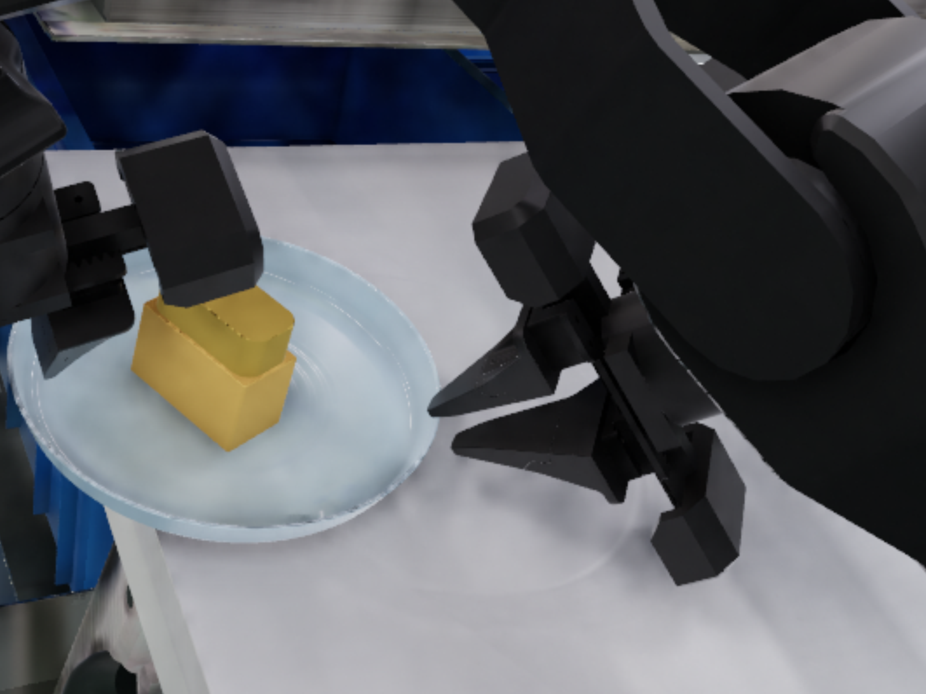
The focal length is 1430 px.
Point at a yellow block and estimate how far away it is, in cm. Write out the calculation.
Position in the image: (190, 361)
Endpoints: (173, 406), (269, 294)
Size in the image = sqrt((269 - 173)^2 + (406 - 294)^2) = 148 px
Physical size: about 6.5 cm
Distance = focal length * physical size / size in the image = 1430 * 6.5 / 148 = 62.8 cm
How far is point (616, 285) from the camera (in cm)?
78.7
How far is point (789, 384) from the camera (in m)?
0.237
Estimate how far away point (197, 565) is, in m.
0.549
